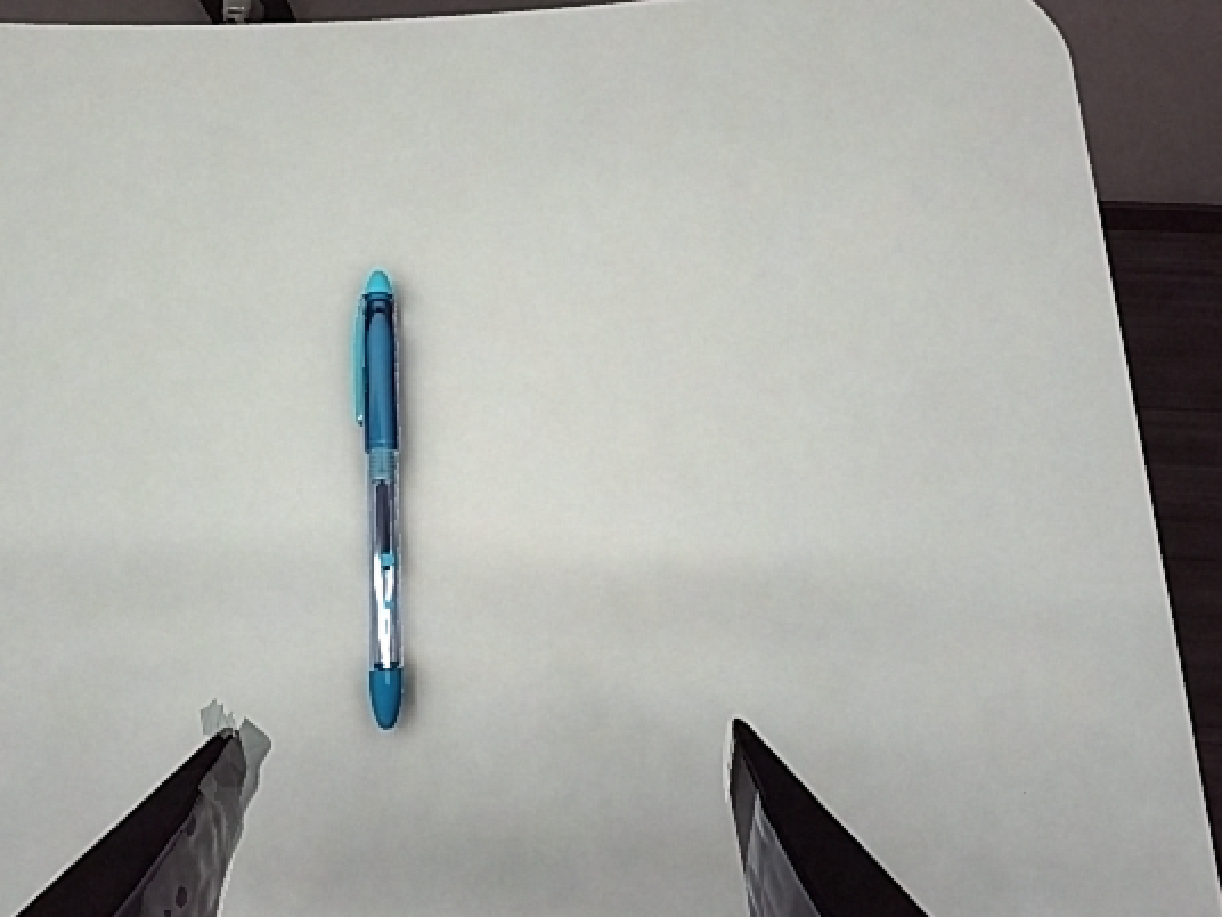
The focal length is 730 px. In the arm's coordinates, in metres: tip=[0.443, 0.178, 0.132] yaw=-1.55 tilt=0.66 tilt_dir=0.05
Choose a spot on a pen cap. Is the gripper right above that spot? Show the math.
Pen cap: at (377, 418)
Spot straight below the gripper: (525, 681)
Error right in the image ≈ -0.047 m
Error up in the image ≈ 0.085 m
Image right, in the arm's axes = (cos(yaw), sin(yaw)) = (cos(-1.55), sin(-1.55)) = (0.021, -1.000)
Image up, in the arm's axes = (-sin(yaw), cos(yaw)) = (1.000, 0.021)
Move = error right × image right + error up × image up = -0.047 × (0.021, -1.000) + 0.085 × (1.000, 0.021) = (0.084, 0.049) m
New position = tip + move = (0.443, 0.178) + (0.084, 0.049) = (0.527, 0.227) m
Distance to move = √(0.084² + 0.049²) = 0.097 m
Lined up (within 0.02 m)? 0.097 ≥ 0.02, so no
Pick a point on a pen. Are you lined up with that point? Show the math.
Pen: at (381, 473)
Spot straight below the gripper: (525, 681)
Error right in the image ≈ -0.046 m
Error up in the image ≈ 0.067 m
Image right, in the arm's axes = (cos(yaw), sin(yaw)) = (cos(-1.55), sin(-1.55)) = (0.021, -1.000)
Image up, in the arm's axes = (-sin(yaw), cos(yaw)) = (1.000, 0.021)
Move = error right × image right + error up × image up = -0.046 × (0.021, -1.000) + 0.067 × (1.000, 0.021) = (0.066, 0.047) m
New position = tip + move = (0.443, 0.178) + (0.066, 0.047) = (0.509, 0.225) m
Distance to move = √(0.066² + 0.047²) = 0.081 m
Lined up (within 0.02 m)? 0.081 ≥ 0.02, so no
